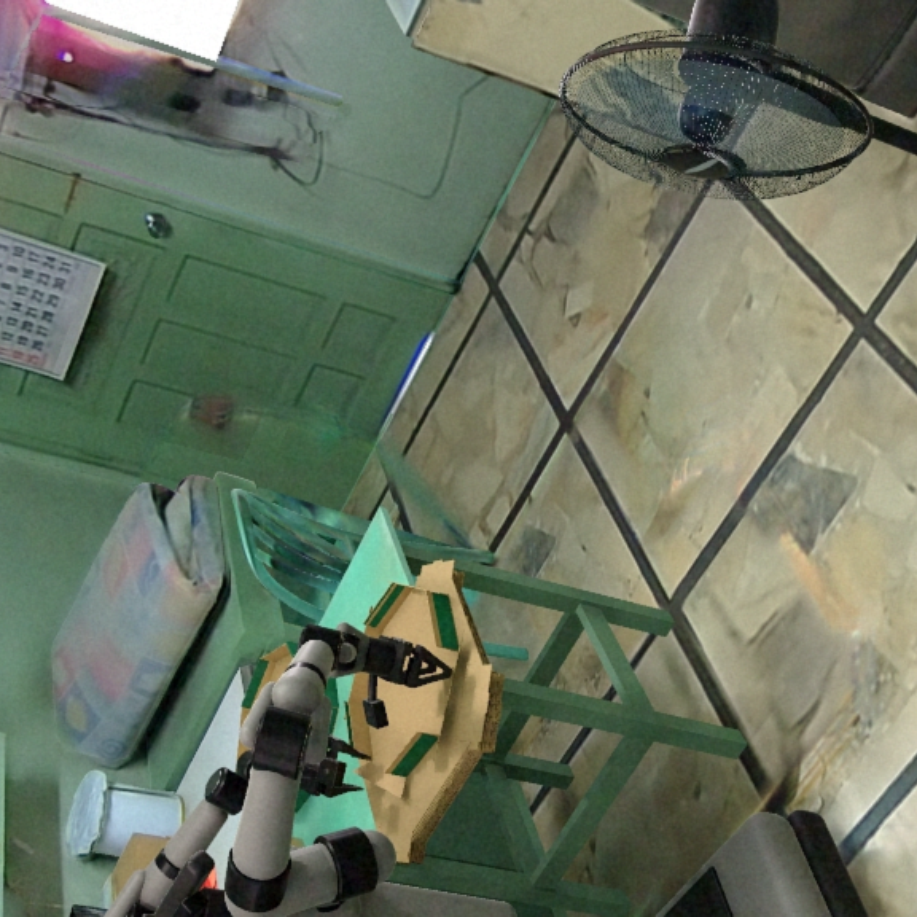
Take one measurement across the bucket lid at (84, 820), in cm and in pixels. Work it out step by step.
Actual span ≈ 20.6 cm
Edges: (75, 859), (97, 770)
Span in pixels = sqrt((97 - 75)^2 + (859 - 770)^2) = 92 px
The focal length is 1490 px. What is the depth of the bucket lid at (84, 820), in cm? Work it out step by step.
Depth = focal length * actual span / span in pixels = 1490 * 20.6 / 92 = 333.6 cm
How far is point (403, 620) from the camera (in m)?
2.642
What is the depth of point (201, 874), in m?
2.118
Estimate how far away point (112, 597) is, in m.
3.634
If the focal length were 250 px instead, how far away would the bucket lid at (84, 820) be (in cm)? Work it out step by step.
Depth = focal length * actual span / span in pixels = 250 * 20.6 / 92 = 56.0 cm
